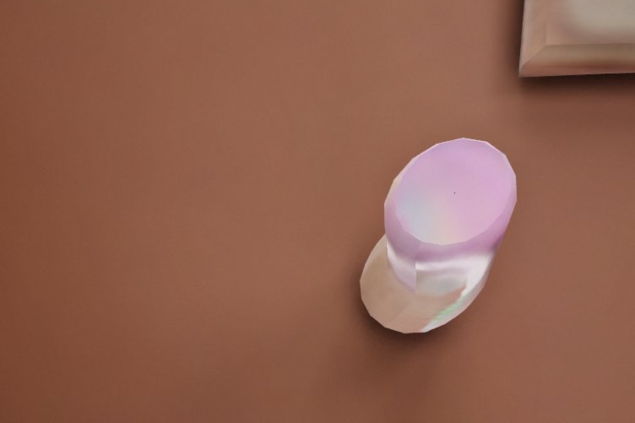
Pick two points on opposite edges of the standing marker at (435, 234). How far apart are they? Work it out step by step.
Actual size ≈ 2.1 cm
Endpoints: (384, 214), (494, 257)
Apparent size = √((494 - 384)² + (257 - 214)²) = 118 px
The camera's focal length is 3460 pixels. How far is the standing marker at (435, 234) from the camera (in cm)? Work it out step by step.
Depth = focal length · actual size / apparent size = 3460 · 2.1 / 118 = 61.6 cm
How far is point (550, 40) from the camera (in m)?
0.643
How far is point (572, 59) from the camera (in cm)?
64.6
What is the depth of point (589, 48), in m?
0.644
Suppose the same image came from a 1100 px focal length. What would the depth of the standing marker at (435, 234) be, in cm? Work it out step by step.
Depth = focal length · actual size / apparent size = 1100 · 2.1 / 118 = 19.6 cm
